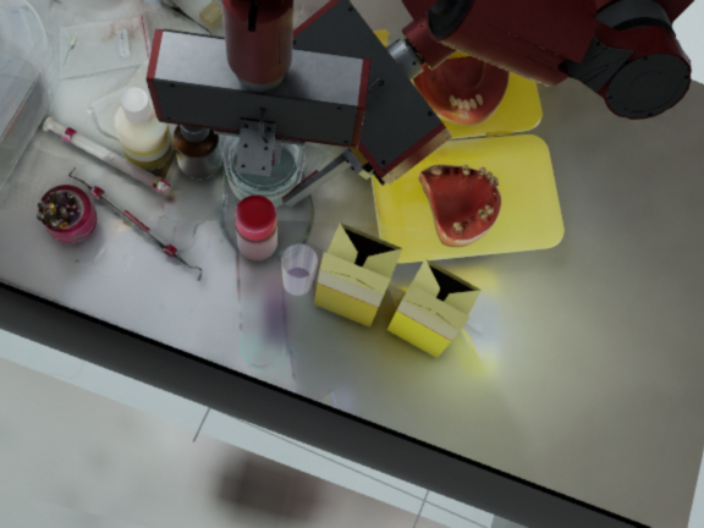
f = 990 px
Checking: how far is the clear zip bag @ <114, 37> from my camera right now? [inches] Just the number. 37.9
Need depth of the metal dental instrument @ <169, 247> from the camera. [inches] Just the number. 35.5
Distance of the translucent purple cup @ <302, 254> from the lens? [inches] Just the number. 34.5
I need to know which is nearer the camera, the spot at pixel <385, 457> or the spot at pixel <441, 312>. spot at pixel <441, 312>
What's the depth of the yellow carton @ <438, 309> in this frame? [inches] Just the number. 30.7
